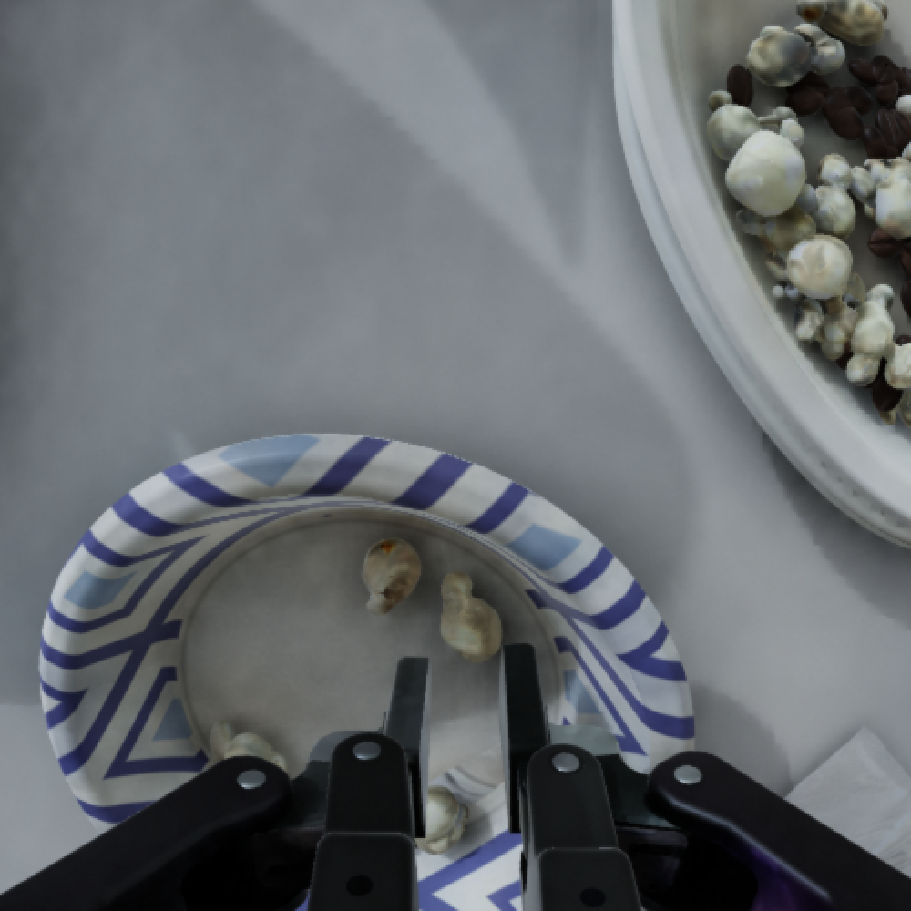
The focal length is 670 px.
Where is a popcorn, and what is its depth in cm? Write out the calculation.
Position in the image: (458, 620)
Edge pixels: (440, 588), (493, 655)
Apparent size = sqrt((493 - 440)^2 + (655 - 588)^2) = 85 px
Physical size: about 1.9 cm
Depth = focal length * physical size / apparent size = 670 * 1.9 / 85 = 15.0 cm
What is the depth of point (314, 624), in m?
0.16
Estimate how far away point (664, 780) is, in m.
0.09
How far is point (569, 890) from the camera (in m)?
0.07
